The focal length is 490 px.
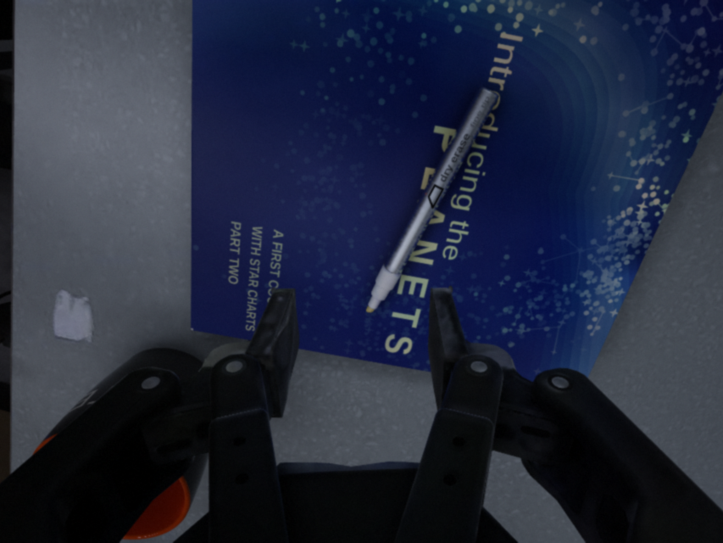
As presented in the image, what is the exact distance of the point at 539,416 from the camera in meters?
0.112

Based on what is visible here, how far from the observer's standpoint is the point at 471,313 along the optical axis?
27.0cm

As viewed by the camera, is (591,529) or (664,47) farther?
(664,47)

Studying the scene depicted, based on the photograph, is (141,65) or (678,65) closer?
(678,65)

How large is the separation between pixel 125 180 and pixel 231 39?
11.6 cm

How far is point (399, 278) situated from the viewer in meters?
0.263

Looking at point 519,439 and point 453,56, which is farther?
point 453,56

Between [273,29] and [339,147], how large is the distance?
5.7cm

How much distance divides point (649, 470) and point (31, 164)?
326 mm

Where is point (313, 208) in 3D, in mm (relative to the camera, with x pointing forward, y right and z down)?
(248, -24, -32)

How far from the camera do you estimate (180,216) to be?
0.294m

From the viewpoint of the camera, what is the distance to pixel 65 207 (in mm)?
297

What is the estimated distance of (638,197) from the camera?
0.234 meters

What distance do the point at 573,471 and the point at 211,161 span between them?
7.98 inches

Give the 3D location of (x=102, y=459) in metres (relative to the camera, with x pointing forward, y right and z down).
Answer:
(0.101, -0.052, 0.038)

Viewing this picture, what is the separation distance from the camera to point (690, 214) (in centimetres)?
27.2

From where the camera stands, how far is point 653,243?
0.281m
